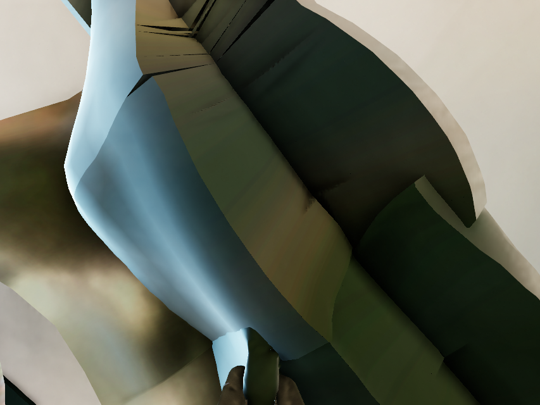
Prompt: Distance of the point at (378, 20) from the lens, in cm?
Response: Approximately 21.2 centimeters

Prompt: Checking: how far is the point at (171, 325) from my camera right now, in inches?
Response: Approximately 5.0 inches

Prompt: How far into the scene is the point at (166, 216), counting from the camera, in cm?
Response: Approximately 8.8 centimeters

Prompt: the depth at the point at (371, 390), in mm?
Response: Approximately 79 millimeters

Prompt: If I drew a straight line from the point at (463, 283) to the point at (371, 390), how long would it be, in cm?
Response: Approximately 4.0 centimeters

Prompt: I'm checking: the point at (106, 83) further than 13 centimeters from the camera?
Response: No

